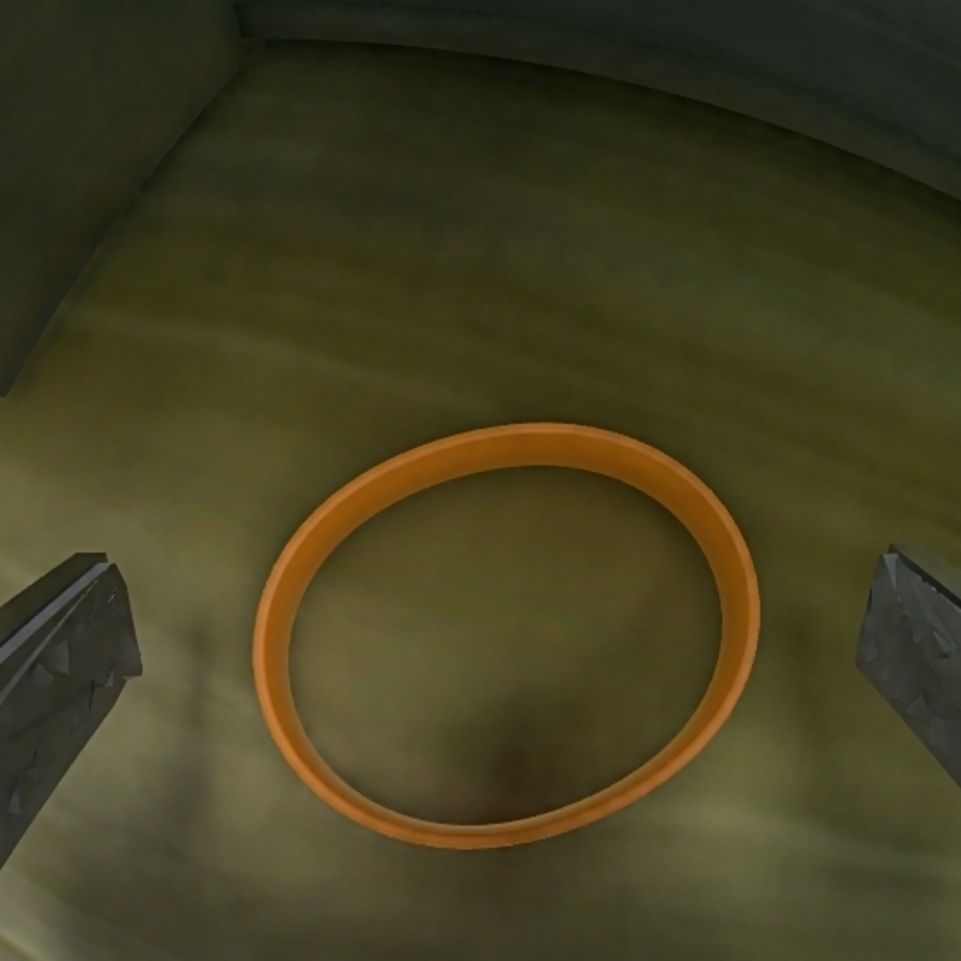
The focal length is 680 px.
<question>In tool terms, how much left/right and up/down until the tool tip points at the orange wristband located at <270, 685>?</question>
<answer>Left by 31 millimetres, then down by 15 millimetres</answer>
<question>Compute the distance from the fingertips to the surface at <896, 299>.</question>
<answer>116 millimetres</answer>
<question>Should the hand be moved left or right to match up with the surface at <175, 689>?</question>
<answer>Left</answer>
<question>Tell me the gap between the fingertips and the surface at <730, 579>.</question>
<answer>42 millimetres</answer>
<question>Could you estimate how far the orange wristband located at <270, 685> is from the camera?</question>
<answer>86 millimetres</answer>
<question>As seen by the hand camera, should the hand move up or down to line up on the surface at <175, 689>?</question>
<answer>Down</answer>
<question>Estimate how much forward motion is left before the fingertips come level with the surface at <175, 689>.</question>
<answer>18 millimetres</answer>
